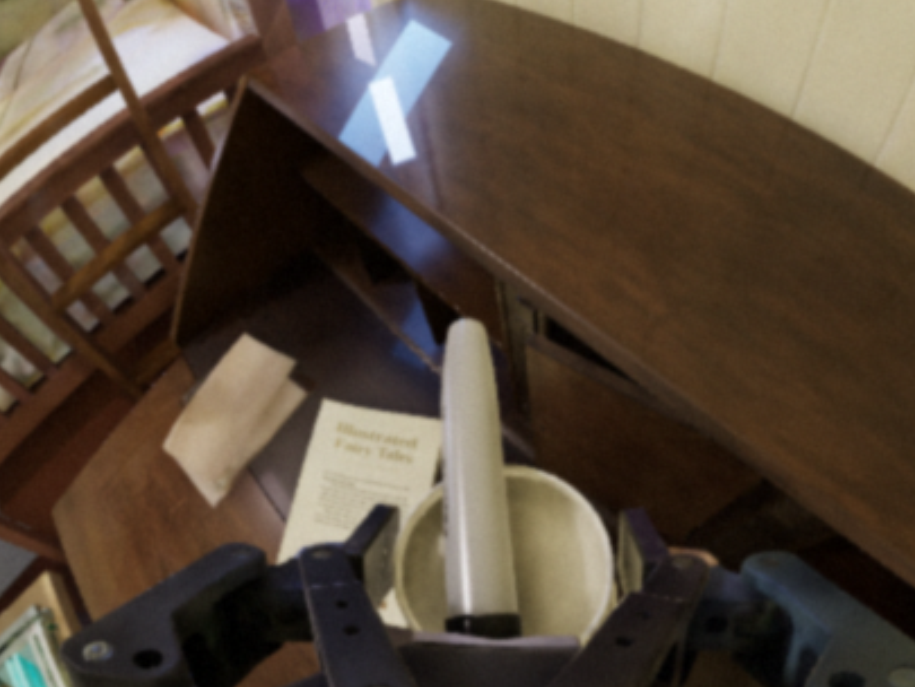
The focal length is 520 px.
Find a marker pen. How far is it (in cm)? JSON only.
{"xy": [464, 392], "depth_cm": 13.7}
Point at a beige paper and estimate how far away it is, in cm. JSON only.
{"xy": [222, 437], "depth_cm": 47.3}
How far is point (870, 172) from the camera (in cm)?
33.4
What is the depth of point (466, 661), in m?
0.070
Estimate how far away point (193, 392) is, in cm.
51.4
